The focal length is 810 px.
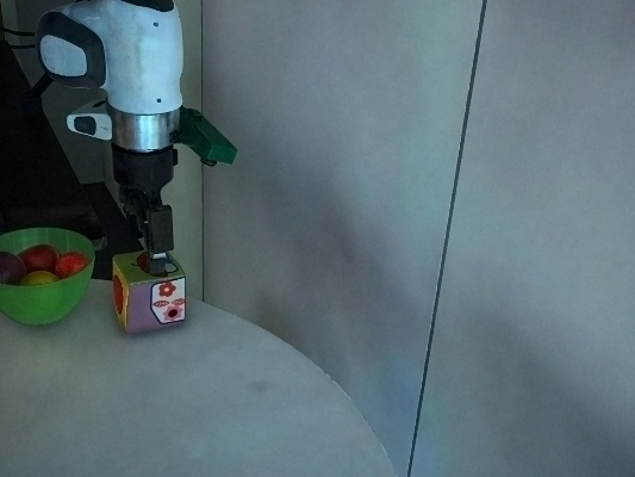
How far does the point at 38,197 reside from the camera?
143.5cm

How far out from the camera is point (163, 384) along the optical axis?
98.6 centimetres

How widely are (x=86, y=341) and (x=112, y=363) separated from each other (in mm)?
60

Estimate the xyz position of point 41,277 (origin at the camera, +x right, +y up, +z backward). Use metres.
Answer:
(-0.353, -0.049, -1.032)

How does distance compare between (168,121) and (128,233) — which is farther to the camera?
(128,233)

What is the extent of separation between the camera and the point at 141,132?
941 mm

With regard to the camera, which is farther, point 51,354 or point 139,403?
point 51,354

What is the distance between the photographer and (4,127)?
170.8 centimetres

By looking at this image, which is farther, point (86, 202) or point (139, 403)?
point (86, 202)

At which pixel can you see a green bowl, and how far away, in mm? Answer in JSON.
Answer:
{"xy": [22, 303], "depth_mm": 1016}

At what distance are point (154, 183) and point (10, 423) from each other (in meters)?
0.322

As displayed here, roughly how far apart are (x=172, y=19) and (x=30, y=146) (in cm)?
84.2

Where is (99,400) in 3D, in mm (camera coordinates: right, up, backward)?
(-258, -191, -954)

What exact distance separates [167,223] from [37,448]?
0.294 meters

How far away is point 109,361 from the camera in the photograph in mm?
1017

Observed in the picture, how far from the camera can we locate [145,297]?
1048 mm

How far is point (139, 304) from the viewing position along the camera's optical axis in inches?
41.32

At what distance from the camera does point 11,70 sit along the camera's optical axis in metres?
2.031
